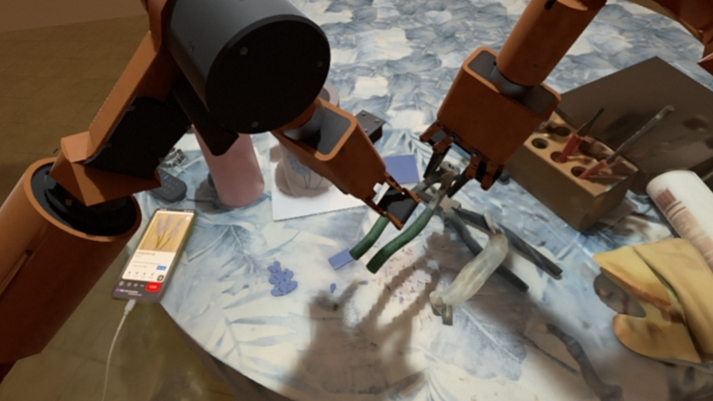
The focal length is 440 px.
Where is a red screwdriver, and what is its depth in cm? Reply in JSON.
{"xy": [568, 150], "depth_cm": 61.0}
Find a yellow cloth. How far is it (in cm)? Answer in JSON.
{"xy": [675, 305], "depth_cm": 50.6}
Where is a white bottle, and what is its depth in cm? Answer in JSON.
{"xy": [686, 192], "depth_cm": 57.5}
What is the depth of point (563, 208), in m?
0.616
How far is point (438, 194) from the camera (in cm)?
52.3
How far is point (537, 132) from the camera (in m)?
0.658
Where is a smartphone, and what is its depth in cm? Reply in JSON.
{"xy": [141, 275], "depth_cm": 63.5}
